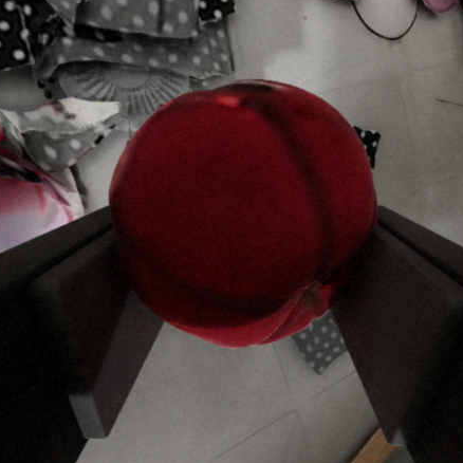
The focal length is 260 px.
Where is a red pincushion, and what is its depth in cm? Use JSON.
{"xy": [235, 161], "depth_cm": 3.1}
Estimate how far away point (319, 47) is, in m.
0.153
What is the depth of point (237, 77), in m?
0.139
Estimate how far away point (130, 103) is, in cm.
11.5
